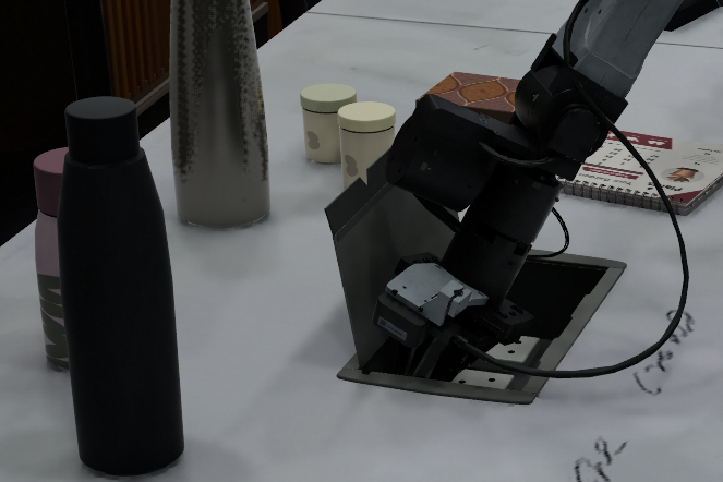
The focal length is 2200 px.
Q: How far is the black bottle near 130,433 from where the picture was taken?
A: 1.49 metres.
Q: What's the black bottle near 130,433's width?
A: 0.07 metres.
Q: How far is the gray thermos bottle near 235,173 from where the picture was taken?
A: 1.89 metres.
